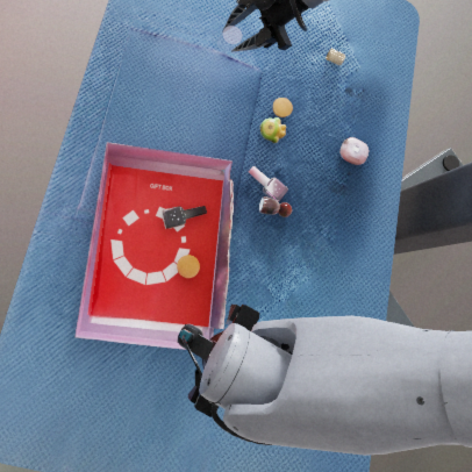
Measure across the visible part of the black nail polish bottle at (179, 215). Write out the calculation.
Actual span ≈ 8.1 cm
Opposite edges: (163, 220), (206, 209)
Span in pixels = √((206 − 163)² + (220 − 209)²) = 44 px
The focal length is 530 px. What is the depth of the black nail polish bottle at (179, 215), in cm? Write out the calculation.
Depth = focal length × actual span / span in pixels = 530 × 8.1 / 44 = 97.6 cm
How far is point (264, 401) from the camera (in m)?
0.491
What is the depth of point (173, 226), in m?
0.931
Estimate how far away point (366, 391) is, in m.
0.412
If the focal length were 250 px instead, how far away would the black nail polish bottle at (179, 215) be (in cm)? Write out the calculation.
Depth = focal length × actual span / span in pixels = 250 × 8.1 / 44 = 46.0 cm
